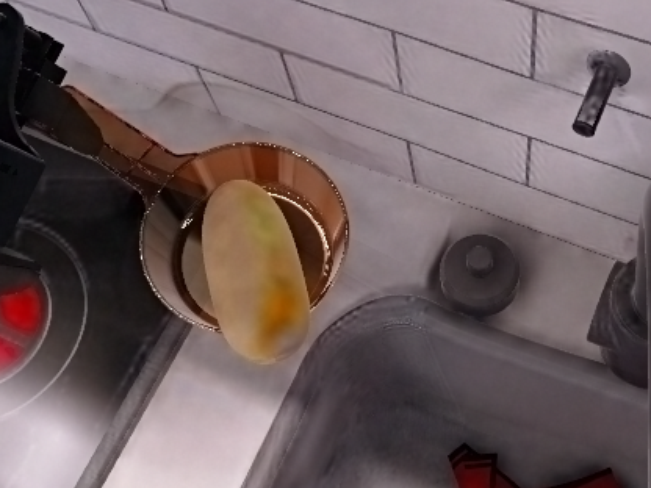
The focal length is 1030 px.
Distance of the spot at pixel [130, 362] from the lens, in cm? Answer in JSON.
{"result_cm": 42.4}
Depth to the dark sink plug near [479, 271], please. [cm] Answer in JSON.
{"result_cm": 39.8}
Please report the distance between the lens and the yellow oblong toy food near [276, 324]. [cm] Answer in JSON.
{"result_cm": 36.9}
